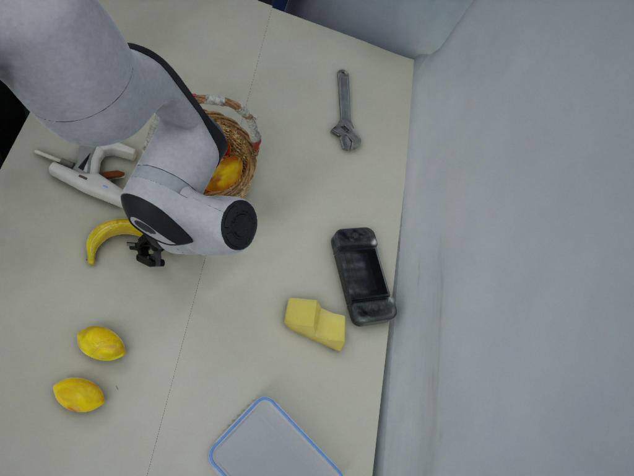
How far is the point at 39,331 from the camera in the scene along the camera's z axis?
914 millimetres

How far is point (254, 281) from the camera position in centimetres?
107.5

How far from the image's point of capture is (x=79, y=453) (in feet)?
2.81

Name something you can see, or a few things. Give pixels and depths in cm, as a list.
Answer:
- black handheld game console [358,287]: 110.3 cm
- silver adjustable wrench [346,139]: 129.3 cm
- yellow block [309,312]: 104.3 cm
- yellow banana [92,242]: 98.2 cm
- yellow lemon [67,396]: 84.4 cm

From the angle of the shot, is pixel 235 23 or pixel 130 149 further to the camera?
pixel 235 23

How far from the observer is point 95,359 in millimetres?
922

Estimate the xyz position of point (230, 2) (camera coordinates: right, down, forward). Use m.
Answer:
(-0.217, -0.587, 1.381)

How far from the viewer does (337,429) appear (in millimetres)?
1000

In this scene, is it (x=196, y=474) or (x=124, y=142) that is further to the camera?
(x=124, y=142)

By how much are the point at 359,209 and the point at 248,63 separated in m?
0.44

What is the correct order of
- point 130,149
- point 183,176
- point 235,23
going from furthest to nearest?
1. point 235,23
2. point 130,149
3. point 183,176

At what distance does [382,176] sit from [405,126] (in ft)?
0.60

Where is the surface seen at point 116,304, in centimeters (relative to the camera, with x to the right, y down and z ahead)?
(-35.2, 11.7, 97.2)

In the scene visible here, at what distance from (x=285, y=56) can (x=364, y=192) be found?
405 mm

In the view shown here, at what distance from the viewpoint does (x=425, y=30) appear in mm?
1374

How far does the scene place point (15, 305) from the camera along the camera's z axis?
91.9cm

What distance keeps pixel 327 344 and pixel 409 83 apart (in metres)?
0.77

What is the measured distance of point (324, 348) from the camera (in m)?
1.06
